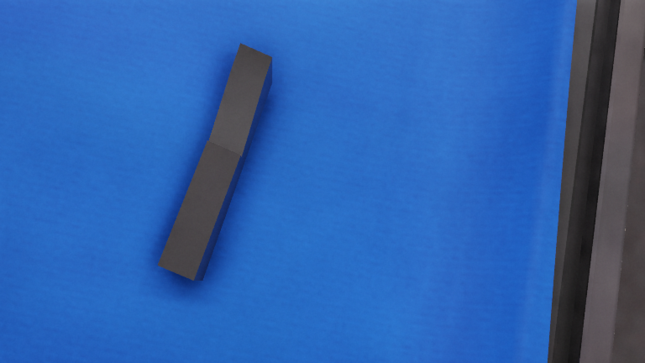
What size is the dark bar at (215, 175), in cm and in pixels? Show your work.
Real size ≈ 5.5 cm
Endpoints: (179, 274), (262, 53)
Size in the image = sqrt((262 - 179)^2 + (274 - 53)^2) = 236 px
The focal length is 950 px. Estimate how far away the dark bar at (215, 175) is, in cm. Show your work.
Distance = focal length * real size / size in the image = 950 * 5.5 / 236 = 22.1 cm
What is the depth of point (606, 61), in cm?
22.9
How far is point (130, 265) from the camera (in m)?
0.216
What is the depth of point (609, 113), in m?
0.220
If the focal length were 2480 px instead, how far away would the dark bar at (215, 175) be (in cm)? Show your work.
Distance = focal length * real size / size in the image = 2480 * 5.5 / 236 = 57.8 cm
